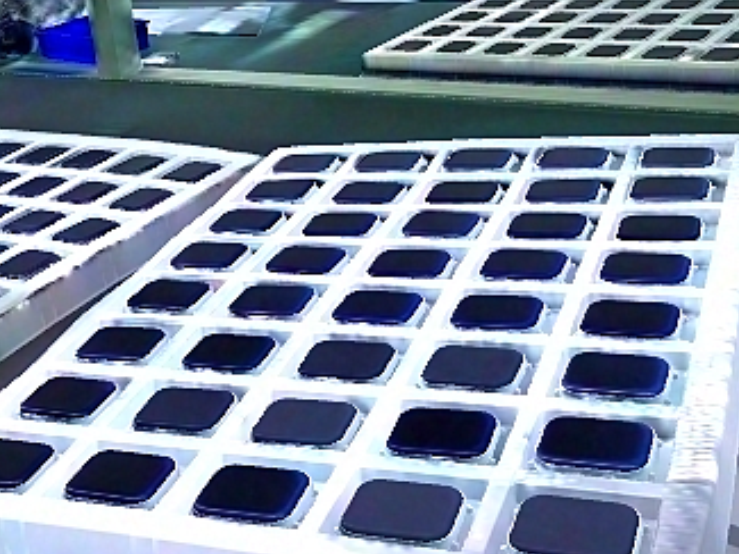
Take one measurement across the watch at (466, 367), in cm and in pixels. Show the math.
Actual size ≈ 4.4 cm
Endpoints: (425, 365), (525, 372)
Apparent size = sqrt((525 - 425)^2 + (372 - 365)^2) = 100 px
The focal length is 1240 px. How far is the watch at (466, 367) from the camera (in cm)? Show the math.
Depth = focal length * actual size / apparent size = 1240 * 4.4 / 100 = 54.6 cm
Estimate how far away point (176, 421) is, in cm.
55.9
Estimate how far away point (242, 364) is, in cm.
60.0
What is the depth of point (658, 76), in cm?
114.0
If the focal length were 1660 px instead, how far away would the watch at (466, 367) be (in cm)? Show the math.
Depth = focal length * actual size / apparent size = 1660 * 4.4 / 100 = 73.0 cm
